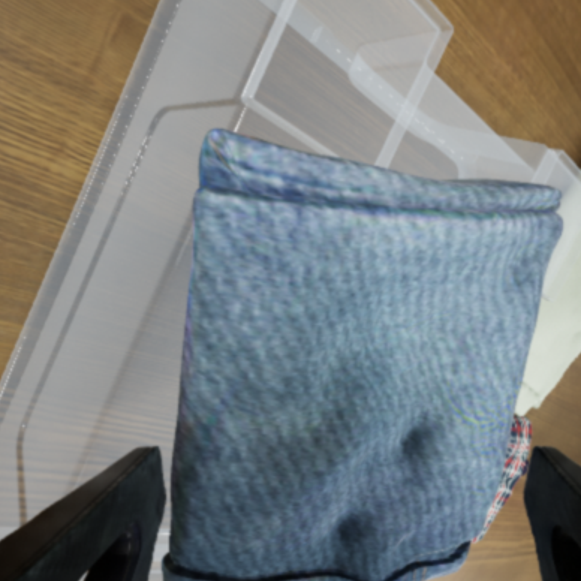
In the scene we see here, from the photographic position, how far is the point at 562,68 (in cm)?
42.8

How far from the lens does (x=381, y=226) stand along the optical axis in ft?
0.554

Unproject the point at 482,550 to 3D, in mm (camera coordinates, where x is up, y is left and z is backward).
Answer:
(-375, -278, -657)

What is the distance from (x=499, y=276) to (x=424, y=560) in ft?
0.519

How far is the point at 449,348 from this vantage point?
22.4cm

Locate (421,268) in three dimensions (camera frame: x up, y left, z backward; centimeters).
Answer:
(0.9, -5.3, -18.8)

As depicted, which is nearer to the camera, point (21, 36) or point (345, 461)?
point (345, 461)

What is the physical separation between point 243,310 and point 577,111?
459 mm

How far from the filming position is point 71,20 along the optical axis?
0.257m

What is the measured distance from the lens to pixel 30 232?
27.8 cm

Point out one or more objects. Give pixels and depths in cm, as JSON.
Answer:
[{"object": "blue folded cloth", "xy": [370, 403], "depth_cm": 19.6}]

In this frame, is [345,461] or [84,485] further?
[345,461]

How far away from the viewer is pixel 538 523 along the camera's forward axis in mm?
84

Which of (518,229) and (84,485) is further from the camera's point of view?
(518,229)

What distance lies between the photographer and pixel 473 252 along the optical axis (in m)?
0.193

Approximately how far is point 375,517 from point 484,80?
1.155ft

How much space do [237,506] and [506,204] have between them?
16.7 cm

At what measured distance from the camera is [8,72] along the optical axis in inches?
9.93
